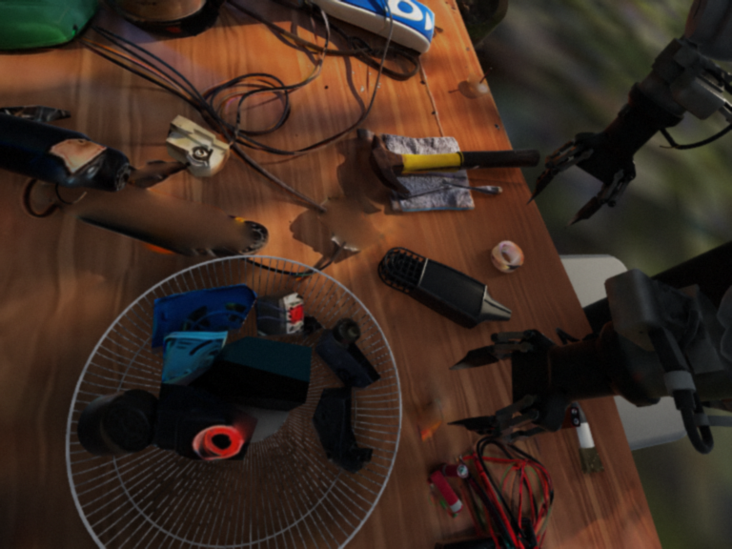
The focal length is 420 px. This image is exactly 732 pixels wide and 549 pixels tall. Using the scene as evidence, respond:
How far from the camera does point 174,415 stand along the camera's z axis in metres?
0.40

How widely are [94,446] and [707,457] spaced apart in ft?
5.33

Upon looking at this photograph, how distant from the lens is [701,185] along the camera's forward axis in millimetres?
1919

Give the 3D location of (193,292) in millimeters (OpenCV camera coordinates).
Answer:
(-203, 21, 492)

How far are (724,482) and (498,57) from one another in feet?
5.91

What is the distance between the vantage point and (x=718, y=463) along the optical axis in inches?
50.38

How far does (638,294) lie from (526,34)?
2.25 metres

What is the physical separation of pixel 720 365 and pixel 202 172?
1.979ft

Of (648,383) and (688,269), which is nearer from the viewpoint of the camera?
(648,383)

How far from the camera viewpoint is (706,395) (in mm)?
285

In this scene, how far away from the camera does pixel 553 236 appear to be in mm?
1511

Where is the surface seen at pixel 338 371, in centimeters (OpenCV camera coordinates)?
(-3.3, 11.9, 51.4)

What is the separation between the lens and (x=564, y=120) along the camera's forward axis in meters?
1.84

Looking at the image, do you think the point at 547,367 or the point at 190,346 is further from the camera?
the point at 190,346

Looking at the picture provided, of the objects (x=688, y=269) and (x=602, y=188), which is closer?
(x=602, y=188)

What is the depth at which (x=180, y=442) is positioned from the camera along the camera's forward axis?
0.40 metres

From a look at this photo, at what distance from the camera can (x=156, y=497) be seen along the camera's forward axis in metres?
0.43
